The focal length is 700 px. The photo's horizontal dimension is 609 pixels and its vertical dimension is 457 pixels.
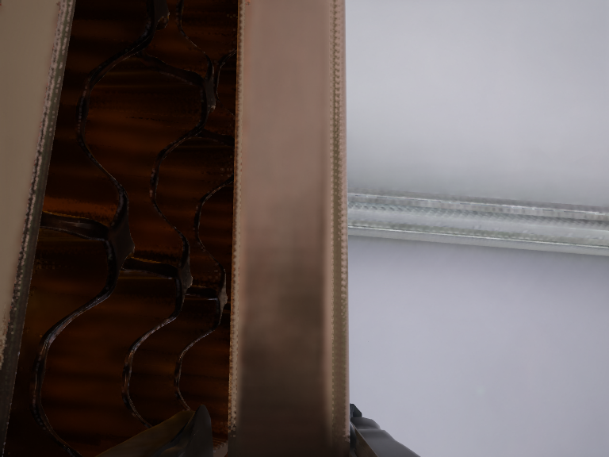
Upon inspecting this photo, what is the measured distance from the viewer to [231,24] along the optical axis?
0.210 meters

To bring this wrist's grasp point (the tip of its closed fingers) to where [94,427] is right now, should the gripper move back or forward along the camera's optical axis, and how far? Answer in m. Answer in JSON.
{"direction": "forward", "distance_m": 0.058}

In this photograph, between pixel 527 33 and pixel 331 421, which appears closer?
pixel 331 421

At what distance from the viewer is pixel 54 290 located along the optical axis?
109mm

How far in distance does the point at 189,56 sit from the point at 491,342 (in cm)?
41.2

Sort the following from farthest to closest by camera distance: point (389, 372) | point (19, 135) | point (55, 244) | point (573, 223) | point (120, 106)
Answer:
point (573, 223)
point (389, 372)
point (120, 106)
point (55, 244)
point (19, 135)

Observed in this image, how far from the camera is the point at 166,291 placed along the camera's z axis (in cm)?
15.1

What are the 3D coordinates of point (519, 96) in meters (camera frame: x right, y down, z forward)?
(0.152, -0.093, 0.496)

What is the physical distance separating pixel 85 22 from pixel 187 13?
95mm

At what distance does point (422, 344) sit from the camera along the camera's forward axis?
0.519 m

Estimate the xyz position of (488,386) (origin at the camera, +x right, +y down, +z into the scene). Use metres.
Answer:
(0.130, 0.111, 0.495)

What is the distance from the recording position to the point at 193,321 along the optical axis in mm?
193

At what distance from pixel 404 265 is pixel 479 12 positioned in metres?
0.208

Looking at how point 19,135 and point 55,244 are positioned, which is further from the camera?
point 55,244

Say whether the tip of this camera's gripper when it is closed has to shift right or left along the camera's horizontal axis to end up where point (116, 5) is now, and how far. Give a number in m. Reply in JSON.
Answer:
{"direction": "left", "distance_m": 0.029}

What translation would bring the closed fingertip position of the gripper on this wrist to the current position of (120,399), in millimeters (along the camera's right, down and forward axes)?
(-37, 16, 60)

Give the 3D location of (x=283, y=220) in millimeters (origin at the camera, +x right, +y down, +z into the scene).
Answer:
(-2, -1, 71)

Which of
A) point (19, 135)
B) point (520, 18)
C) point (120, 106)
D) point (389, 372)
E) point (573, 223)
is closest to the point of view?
point (19, 135)

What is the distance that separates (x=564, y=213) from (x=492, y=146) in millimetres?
90

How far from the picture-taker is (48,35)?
6.7cm

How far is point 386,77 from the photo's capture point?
499 millimetres

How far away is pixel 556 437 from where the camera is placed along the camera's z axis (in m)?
0.468

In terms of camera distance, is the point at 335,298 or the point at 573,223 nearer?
the point at 335,298

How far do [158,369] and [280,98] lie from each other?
0.134 meters

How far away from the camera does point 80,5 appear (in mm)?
118

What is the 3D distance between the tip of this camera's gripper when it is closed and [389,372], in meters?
0.429

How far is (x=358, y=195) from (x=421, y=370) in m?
0.152
